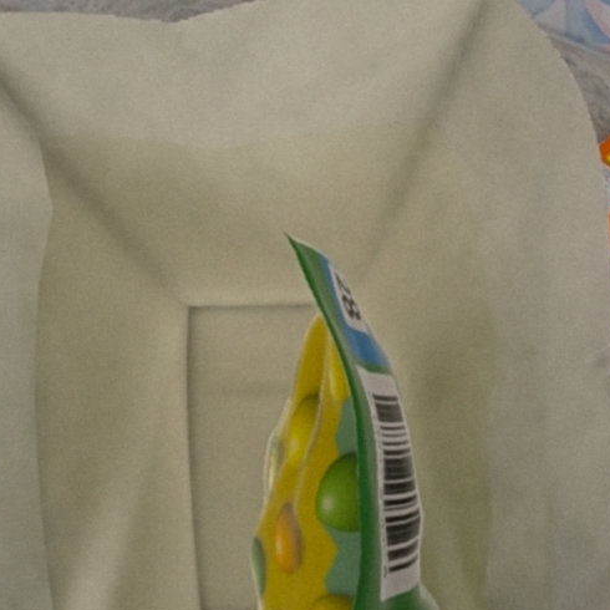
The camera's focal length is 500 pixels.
How far from the camera would you say the green snack bag at x=347, y=591 is (cm)?
Answer:
7.2 cm
Which is farther from the spot the photo was taken from, the surface at x=228, y=268 or the surface at x=120, y=341?
Answer:
the surface at x=228, y=268
Determine whether the surface at x=486, y=533 is positioned at a distance of less than 5 cm from the camera. Return a boolean.
Answer:
false
From the camera's point of view, how much farther is the surface at x=47, y=57 than the surface at x=376, y=518 (cm)?
Answer:
2.5 cm
Please tell me the depth of the surface at x=140, y=375 as seen from the camera. I need it in cm.
Answer:
20.3 cm
